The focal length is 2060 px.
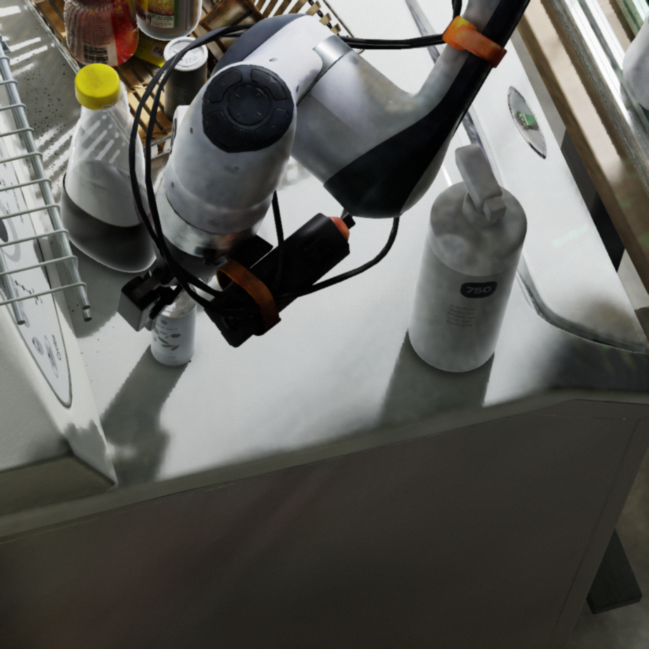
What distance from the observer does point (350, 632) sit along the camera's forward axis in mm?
2260

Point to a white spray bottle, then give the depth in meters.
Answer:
(456, 258), 1.754 meters

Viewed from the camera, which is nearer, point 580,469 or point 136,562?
point 136,562

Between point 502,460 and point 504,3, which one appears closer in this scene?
point 504,3

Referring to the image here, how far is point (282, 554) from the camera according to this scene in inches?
80.07

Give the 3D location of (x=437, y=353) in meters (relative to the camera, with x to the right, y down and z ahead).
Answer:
(0.104, 0.027, 1.887)

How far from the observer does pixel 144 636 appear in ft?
6.888

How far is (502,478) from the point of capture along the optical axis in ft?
6.696

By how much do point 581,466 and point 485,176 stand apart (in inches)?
17.96

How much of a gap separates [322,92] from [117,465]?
0.438 meters

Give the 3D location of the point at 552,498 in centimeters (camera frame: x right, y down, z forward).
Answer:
(23.4, 17.9, 212.1)

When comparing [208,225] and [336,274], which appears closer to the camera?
[208,225]

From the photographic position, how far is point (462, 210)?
1.757 meters

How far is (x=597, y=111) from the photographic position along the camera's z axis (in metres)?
2.265

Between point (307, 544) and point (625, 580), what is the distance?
2.585 feet

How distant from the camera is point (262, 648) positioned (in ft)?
7.287

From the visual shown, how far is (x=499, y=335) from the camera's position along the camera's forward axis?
1.938 meters

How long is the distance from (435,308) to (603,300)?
0.880 feet
